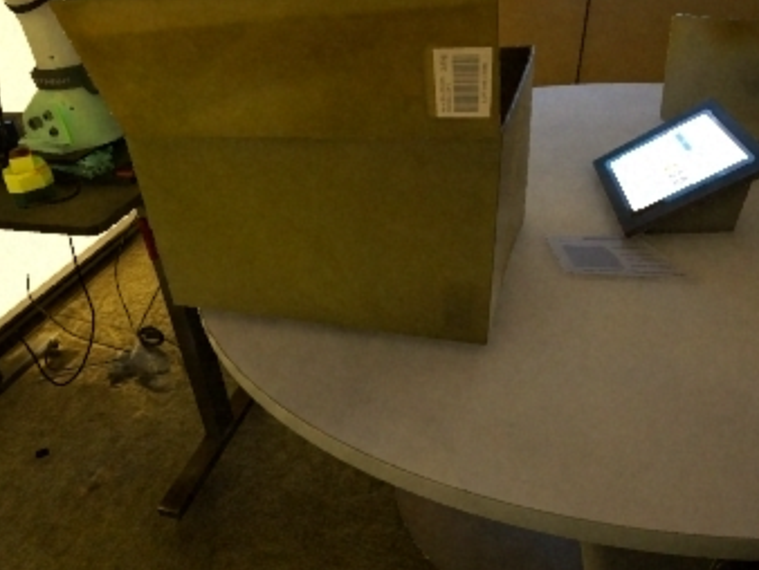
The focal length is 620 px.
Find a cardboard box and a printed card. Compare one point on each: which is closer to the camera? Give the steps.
Cardboard box: pixel (337, 84), depth: about 61.6 cm
Printed card: pixel (602, 250), depth: about 91.7 cm
Depths: 61.6 < 91.7
Closer: cardboard box
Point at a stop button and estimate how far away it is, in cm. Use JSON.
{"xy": [32, 185], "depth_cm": 108.0}
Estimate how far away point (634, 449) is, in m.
0.620
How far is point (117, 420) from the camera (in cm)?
186.0
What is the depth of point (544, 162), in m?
1.199
